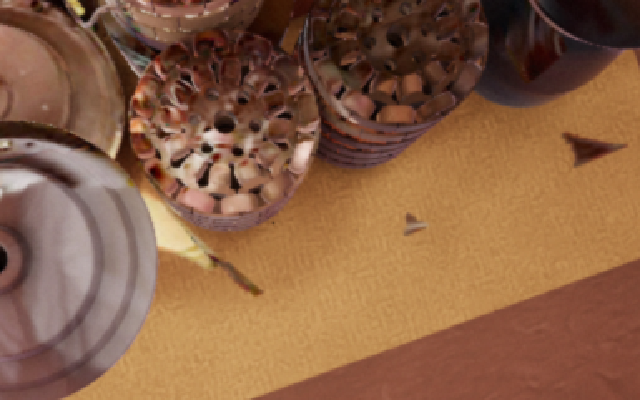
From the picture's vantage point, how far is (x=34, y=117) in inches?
17.68

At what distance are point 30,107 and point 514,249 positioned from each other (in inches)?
15.23

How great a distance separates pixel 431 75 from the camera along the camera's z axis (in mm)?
415

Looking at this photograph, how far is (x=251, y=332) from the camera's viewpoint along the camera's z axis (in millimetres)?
507

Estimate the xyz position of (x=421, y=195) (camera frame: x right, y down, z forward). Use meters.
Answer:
(0.081, -0.003, 0.541)

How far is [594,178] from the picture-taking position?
56.2 centimetres

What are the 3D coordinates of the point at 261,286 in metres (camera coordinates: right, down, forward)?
(-0.047, 0.069, 0.514)

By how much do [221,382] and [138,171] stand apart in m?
0.179

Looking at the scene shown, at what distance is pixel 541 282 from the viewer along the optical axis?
544mm

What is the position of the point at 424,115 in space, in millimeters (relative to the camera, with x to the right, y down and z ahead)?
(63, -51, 414)

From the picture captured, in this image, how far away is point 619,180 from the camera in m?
0.565

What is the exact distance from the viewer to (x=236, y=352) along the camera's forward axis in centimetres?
50.4

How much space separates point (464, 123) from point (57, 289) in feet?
1.156

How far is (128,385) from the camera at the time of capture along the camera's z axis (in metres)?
0.489

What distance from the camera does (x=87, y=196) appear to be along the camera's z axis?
1.197ft
